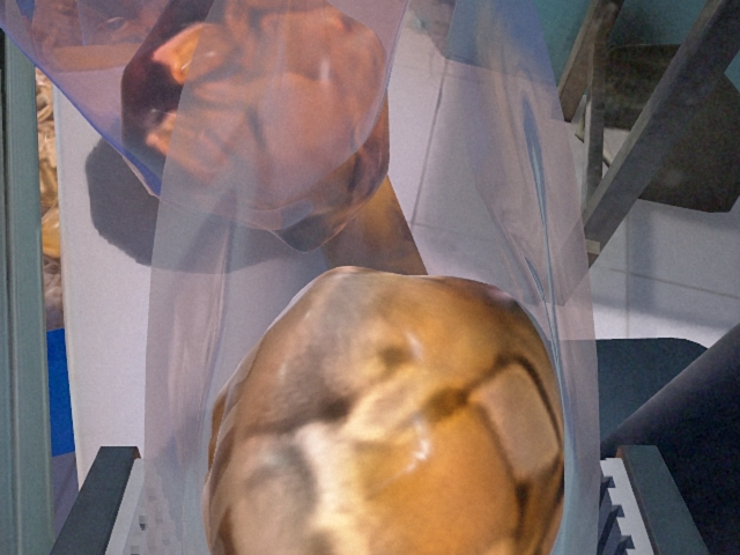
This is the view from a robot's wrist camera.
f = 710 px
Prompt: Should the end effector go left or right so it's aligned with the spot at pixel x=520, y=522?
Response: My answer: right.

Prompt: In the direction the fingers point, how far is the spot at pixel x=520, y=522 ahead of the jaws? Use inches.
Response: Close to 1.8 in.

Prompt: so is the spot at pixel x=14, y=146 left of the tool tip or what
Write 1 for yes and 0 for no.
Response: 1

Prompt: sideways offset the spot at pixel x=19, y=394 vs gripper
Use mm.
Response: 139 mm left or so.

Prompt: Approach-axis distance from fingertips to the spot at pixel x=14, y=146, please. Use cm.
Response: Estimated 24.9 cm.

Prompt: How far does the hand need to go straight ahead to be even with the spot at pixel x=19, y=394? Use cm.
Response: 13.0 cm ahead.

